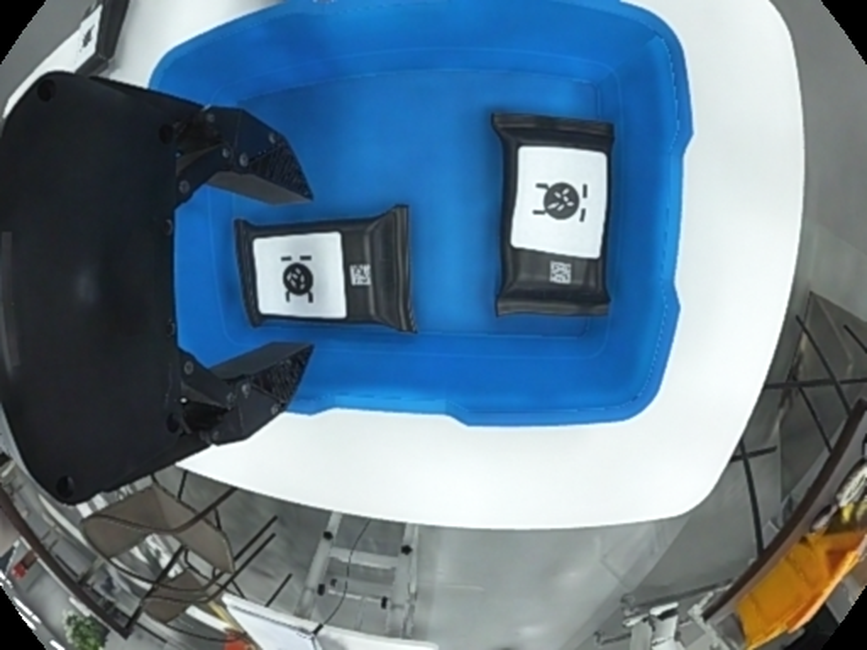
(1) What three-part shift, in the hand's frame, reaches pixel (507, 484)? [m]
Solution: Move 0.139 metres right, 0.193 metres down and 0.090 metres forward.
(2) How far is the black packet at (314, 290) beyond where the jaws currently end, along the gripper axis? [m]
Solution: I'd say 0.026 metres.
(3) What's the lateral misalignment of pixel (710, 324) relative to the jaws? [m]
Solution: Probably 0.309 metres right.
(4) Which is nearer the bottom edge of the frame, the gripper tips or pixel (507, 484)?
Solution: Pixel (507, 484) is closer to the bottom edge than the gripper tips.
